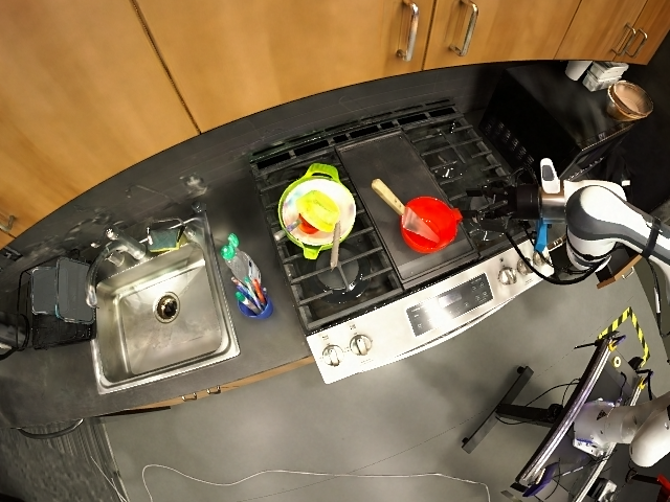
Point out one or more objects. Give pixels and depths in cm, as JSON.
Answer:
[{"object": "stove grate", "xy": [477, 142], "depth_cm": 92.9}, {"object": "sink faucet", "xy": [95, 266], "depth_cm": 71.2}, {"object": "spatula", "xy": [424, 229], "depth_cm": 76.6}, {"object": "round brown container", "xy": [637, 106], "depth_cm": 73.2}]

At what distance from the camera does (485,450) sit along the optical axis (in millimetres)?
1355

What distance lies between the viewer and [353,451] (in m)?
1.408

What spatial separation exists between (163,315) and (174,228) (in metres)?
0.338

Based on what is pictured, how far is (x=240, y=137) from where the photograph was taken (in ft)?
2.766

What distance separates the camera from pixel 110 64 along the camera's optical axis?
265mm

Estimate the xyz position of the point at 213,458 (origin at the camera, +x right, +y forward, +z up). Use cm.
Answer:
(-68.2, 139.4, -116.3)

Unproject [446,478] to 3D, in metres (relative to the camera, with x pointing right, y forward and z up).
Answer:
(0.605, 1.313, -1.236)

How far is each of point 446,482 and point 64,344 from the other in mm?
1885

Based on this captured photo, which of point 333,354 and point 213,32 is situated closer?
point 213,32

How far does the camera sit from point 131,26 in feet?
0.783

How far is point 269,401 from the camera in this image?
4.997ft

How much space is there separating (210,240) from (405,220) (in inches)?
23.06

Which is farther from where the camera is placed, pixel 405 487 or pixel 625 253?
pixel 405 487

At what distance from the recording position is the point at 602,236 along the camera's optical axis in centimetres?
34.4

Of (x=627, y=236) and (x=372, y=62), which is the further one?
(x=372, y=62)

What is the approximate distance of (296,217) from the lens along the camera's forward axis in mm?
784

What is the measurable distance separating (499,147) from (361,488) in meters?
1.725
